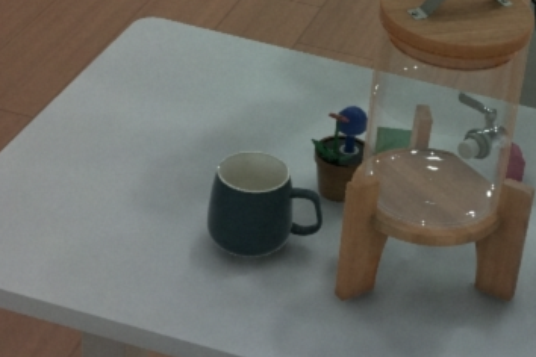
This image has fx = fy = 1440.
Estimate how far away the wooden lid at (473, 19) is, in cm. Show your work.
Actual span ≈ 15.0 cm
Opposite edges: (378, 6), (532, 28)
Apparent span = √((532 - 378)² + (28 - 6)²) = 156 px
Depth = focal length · actual span / apparent span = 1440 · 15.0 / 156 = 138.5 cm
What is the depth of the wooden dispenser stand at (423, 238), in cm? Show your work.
Actual span ≈ 19.2 cm
Opposite edges: (340, 231), (523, 248)
Apparent span = √((523 - 340)² + (248 - 231)²) = 184 px
Depth = focal length · actual span / apparent span = 1440 · 19.2 / 184 = 150.3 cm
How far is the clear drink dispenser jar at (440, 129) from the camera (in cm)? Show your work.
Actual span ≈ 14.5 cm
Opposite edges: (368, 118), (511, 141)
Apparent span = √((511 - 368)² + (141 - 118)²) = 145 px
Depth = focal length · actual span / apparent span = 1440 · 14.5 / 145 = 144.0 cm
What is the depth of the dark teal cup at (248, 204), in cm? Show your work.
Actual span ≈ 11.8 cm
Opposite edges: (208, 204), (320, 204)
Apparent span = 320 - 208 = 112 px
Depth = focal length · actual span / apparent span = 1440 · 11.8 / 112 = 151.7 cm
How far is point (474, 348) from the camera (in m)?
1.457
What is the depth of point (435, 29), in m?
1.360
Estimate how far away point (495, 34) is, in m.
1.367
